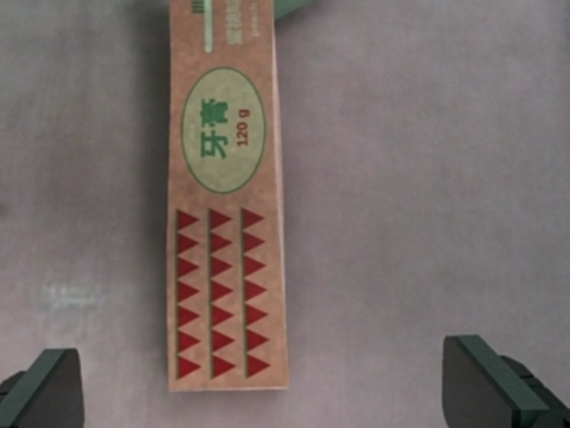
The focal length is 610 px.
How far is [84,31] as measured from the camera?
0.293 metres

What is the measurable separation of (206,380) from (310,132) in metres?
0.125

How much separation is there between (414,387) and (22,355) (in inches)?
6.62

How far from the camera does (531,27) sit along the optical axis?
1.000 ft

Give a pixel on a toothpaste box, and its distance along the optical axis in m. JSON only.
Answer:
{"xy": [223, 122], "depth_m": 0.246}

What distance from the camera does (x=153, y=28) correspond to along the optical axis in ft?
0.969

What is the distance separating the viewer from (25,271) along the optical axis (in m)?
0.264

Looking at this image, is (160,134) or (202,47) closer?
(202,47)

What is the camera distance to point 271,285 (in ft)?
0.760

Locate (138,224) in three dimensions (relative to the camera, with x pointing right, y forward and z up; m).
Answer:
(-0.067, 0.272, -0.005)

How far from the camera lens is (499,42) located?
11.89 inches

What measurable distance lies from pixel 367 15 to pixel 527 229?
0.127 m

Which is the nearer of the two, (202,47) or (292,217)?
(202,47)

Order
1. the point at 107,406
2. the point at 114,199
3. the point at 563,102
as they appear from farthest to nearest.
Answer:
the point at 563,102, the point at 114,199, the point at 107,406

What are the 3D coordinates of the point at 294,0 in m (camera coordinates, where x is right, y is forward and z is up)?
(0.004, 0.290, 0.102)

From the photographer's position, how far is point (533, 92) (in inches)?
11.67

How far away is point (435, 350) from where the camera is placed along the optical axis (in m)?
0.265

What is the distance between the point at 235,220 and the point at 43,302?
0.097 meters
